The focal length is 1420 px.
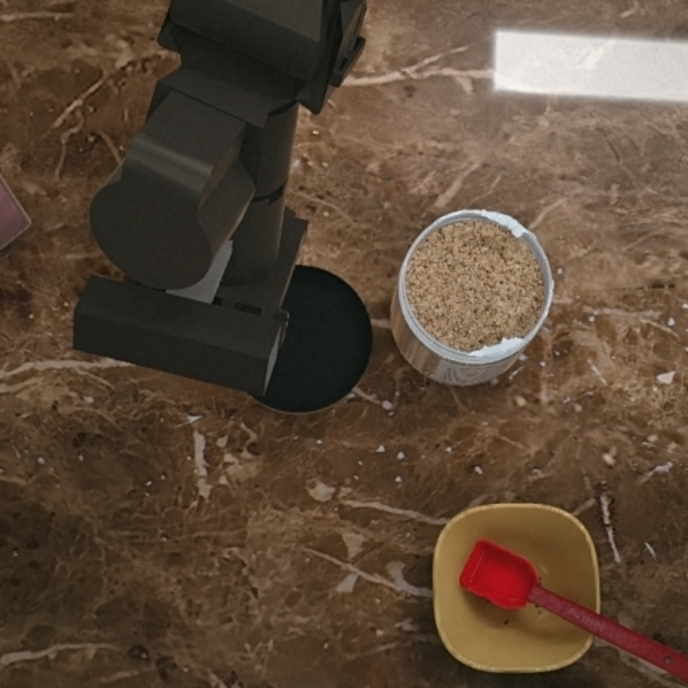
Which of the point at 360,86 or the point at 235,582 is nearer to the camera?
the point at 235,582

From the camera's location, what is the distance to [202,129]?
589 mm

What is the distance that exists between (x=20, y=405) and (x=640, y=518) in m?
0.377

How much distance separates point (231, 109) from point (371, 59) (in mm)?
319

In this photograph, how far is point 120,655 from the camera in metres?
0.823

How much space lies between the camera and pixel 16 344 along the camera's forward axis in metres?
0.858

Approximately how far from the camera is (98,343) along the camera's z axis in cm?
64.3

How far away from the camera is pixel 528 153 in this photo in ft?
2.926

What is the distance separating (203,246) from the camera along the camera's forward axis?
23.33 inches

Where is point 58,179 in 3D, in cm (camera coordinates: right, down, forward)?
(-17.7, -10.2, 88.0)

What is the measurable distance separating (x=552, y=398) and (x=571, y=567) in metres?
0.104

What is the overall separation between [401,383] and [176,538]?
0.163 meters

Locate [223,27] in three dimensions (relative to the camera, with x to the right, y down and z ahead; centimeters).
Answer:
(-5.1, -13.3, 59.7)

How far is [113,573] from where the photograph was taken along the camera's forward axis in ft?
2.730

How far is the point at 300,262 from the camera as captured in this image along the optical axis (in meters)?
0.873

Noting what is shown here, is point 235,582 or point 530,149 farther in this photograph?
point 530,149

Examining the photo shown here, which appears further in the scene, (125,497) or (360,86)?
(360,86)

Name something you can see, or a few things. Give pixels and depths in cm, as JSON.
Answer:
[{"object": "red spoon", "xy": [520, 579], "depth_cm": 82.0}, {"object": "round jar", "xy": [492, 277], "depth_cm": 80.4}]
